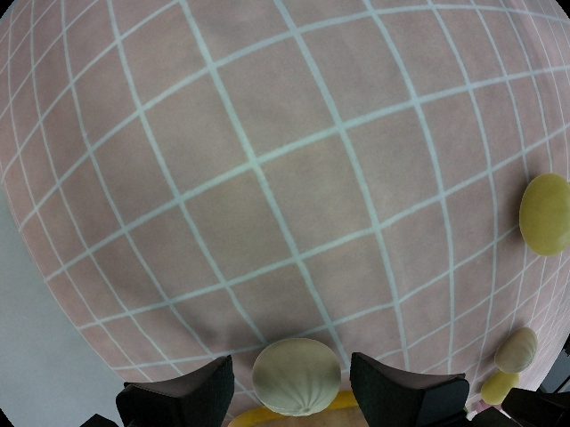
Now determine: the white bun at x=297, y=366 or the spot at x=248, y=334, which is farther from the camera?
The spot at x=248, y=334.
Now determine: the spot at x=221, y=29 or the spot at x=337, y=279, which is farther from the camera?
The spot at x=337, y=279.
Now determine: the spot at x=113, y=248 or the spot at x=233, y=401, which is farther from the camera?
The spot at x=233, y=401.
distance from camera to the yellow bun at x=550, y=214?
0.074m.
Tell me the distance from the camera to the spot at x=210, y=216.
0.104m.
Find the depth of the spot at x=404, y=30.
0.079m.
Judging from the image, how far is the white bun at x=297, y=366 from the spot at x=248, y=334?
0.037m.
